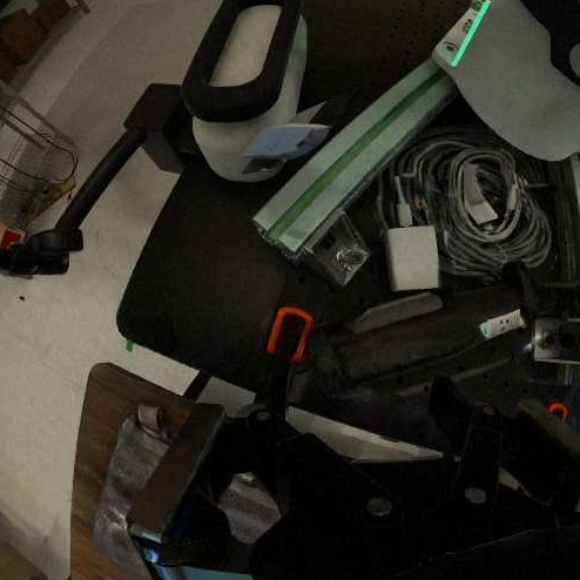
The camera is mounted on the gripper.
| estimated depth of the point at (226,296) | 27.2 cm |
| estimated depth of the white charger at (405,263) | 22.6 cm |
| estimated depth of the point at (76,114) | 116.7 cm |
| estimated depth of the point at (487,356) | 23.8 cm |
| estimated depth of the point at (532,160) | 26.0 cm |
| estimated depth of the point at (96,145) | 112.4 cm |
